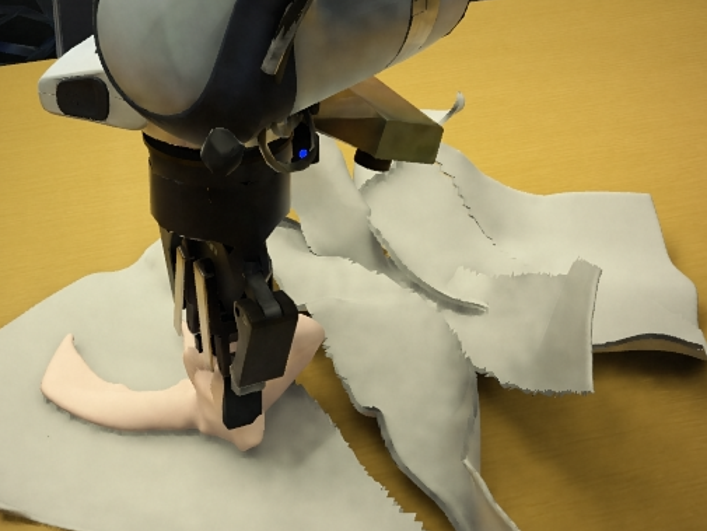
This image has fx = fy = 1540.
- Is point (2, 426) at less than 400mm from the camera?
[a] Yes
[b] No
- [b] No
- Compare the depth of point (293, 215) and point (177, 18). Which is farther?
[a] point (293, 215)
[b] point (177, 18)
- [a] point (293, 215)
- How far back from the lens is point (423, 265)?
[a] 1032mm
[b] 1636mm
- [a] 1032mm
